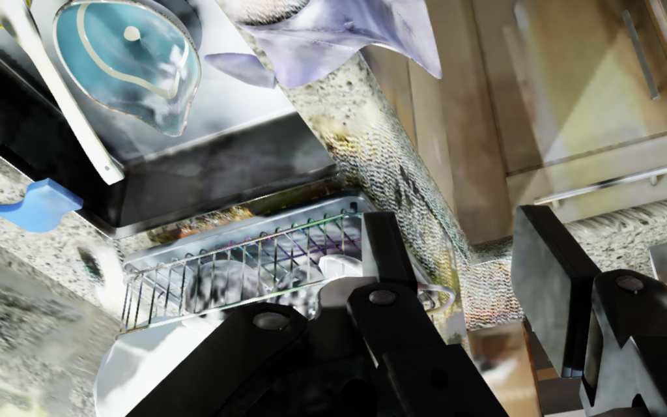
Prompt: Say the depth of the white spatula near (32, 45). Report lengths in meters. Leave out the unit.
Response: 0.795

Prompt: Say the depth of the teal bowl near (128, 70). Report lengths in meters. Leave out the unit.
Response: 0.963

Prompt: Say the depth of the purple cloth near (348, 25). Report lengths in meters. Leave out the unit.
Response: 0.775

Prompt: Say the depth of the spot at (142, 99). Report lengths in meters. Leave out the unit.
Response: 0.971

Prompt: Say the depth of the blue sponge near (44, 195). Report lengths in meters. Leave out the unit.
Response: 0.951

